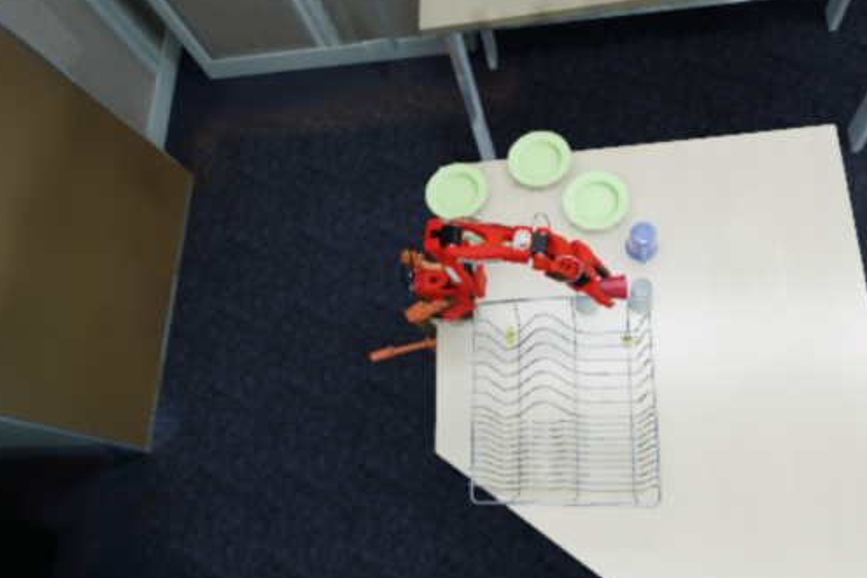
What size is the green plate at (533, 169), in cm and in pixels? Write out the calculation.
Actual span ~ 12.5 cm
Opposite edges: (508, 158), (570, 158)
Span in the image = 570 - 508 = 62 px
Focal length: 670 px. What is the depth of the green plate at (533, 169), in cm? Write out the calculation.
Distance from the camera = focal length * actual span / span in the image = 670 * 12.5 / 62 = 135.1 cm
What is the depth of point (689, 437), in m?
1.14
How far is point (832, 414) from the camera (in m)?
1.11
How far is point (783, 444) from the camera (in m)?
1.11
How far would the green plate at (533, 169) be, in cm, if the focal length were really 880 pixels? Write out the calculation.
Distance from the camera = focal length * actual span / span in the image = 880 * 12.5 / 62 = 177.4 cm
